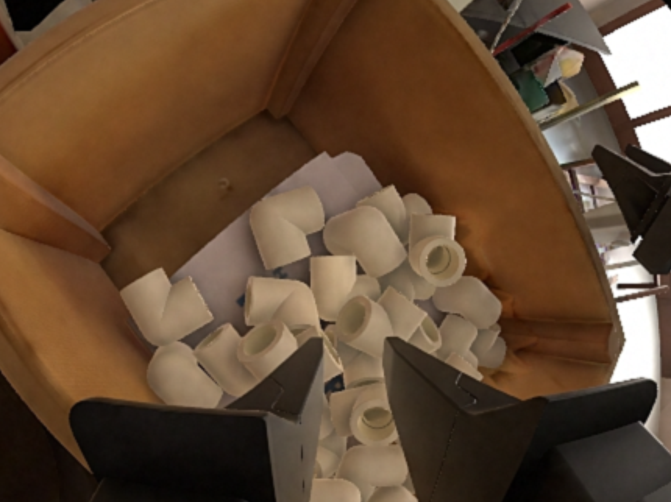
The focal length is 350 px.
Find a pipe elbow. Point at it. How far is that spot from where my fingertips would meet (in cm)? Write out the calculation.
Where the fingertips would meet: at (353, 352), depth ~ 11.2 cm
Pipe elbow: at (379, 237), depth ~ 22.9 cm
Forward = object depth - fingertip depth = 22.9 - 11.2 = 11.7 cm
Right of the fingertips ~ 2.7 cm
Down from the fingertips ~ -5.6 cm
Distance = sqrt(forward**2 + right**2 + down**2) = sqrt(11.7**2 + 2.7**2 + (-5.6)**2) = 13.2 cm
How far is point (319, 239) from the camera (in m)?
0.27
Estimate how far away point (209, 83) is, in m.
0.23
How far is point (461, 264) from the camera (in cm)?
22.1
